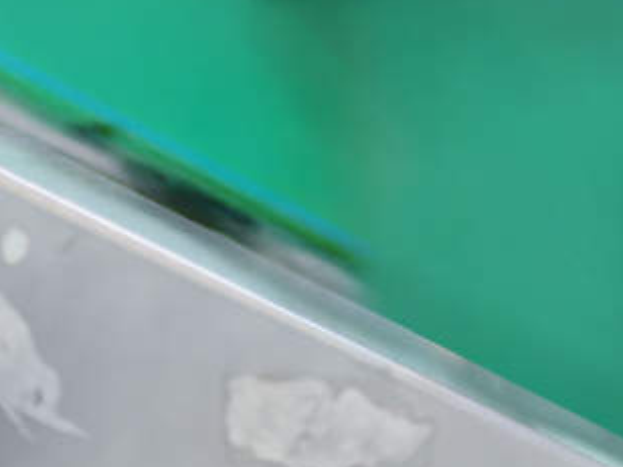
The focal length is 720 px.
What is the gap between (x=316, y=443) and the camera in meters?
0.165

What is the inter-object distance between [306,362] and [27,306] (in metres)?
0.063

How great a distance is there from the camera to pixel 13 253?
151 mm

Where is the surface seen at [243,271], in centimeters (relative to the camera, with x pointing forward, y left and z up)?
(16.3, 1.6, -0.9)

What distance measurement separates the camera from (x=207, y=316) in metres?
0.156

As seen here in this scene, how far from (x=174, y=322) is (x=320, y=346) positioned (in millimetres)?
33

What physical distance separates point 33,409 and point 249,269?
0.059m

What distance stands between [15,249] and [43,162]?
0.022 m

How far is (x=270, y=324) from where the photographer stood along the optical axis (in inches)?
6.17

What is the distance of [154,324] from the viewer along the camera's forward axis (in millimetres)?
156

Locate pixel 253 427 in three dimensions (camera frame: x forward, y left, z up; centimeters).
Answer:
(16.4, 1.3, -4.5)

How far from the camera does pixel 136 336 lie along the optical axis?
6.17 inches

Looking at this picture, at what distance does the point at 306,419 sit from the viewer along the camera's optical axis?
0.536 feet

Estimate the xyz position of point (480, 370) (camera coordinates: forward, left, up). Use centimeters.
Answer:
(18.7, -4.4, -3.6)

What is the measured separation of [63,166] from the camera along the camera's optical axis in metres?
0.166

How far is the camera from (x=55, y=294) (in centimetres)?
15.4

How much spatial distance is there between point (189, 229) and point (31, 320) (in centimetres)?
4.1

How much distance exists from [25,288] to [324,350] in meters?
0.067
